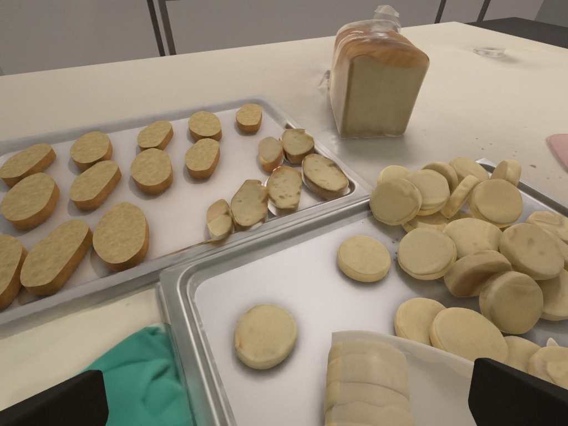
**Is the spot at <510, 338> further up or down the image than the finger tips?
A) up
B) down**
A

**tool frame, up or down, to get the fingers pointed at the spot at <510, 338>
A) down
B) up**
A

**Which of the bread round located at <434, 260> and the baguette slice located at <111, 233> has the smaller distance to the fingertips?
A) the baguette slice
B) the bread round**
B

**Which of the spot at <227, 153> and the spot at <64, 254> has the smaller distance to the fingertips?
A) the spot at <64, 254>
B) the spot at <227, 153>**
A

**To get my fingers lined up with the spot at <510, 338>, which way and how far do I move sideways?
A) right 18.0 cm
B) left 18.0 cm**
A

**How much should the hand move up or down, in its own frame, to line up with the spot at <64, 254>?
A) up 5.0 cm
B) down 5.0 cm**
B

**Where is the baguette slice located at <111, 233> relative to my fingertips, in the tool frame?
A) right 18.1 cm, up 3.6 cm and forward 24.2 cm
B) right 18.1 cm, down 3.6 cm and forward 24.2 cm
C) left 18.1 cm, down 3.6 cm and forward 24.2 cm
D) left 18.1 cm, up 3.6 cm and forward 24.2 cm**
C

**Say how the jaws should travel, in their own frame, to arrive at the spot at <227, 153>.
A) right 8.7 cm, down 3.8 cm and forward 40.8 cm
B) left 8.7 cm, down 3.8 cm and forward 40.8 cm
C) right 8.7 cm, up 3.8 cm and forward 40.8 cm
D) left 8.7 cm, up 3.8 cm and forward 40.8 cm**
D

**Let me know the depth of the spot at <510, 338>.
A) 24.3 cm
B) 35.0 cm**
A

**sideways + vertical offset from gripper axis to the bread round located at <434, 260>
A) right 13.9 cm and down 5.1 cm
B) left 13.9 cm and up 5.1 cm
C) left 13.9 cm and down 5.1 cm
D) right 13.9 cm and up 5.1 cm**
A

